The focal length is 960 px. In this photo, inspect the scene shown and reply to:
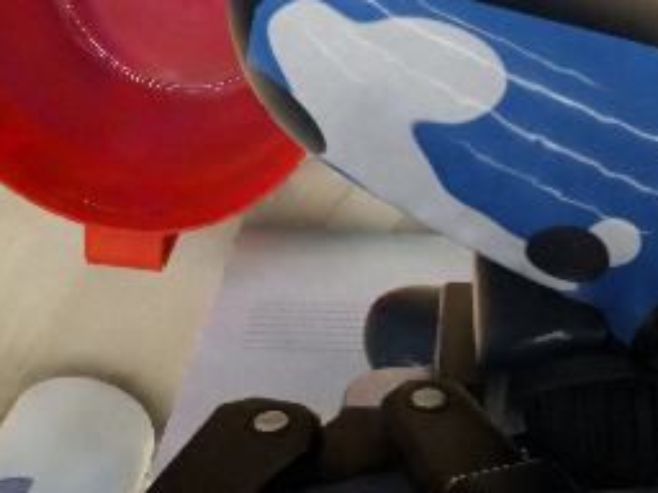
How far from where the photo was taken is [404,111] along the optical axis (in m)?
0.09

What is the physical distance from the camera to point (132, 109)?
1.320 feet

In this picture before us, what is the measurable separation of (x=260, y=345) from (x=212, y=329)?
0.070 ft

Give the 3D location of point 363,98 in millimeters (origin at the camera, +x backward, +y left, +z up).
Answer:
(-86, -3, 13)

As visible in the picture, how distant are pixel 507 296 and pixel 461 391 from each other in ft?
0.04

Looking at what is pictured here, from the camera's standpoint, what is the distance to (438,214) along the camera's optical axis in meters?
0.09

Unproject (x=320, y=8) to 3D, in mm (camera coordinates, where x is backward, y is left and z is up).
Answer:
(-84, 1, 21)

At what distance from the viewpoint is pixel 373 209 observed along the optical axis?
434 mm

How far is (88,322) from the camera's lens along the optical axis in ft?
1.60

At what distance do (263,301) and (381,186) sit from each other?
30.4 cm

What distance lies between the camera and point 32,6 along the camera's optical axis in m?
0.38

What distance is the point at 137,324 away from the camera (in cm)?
48.5

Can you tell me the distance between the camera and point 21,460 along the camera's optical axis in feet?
1.48

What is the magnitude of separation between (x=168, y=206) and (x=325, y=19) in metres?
0.29

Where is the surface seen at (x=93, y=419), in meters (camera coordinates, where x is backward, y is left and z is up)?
(-0.477, 0.107, -0.080)

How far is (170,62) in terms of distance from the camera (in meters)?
0.41
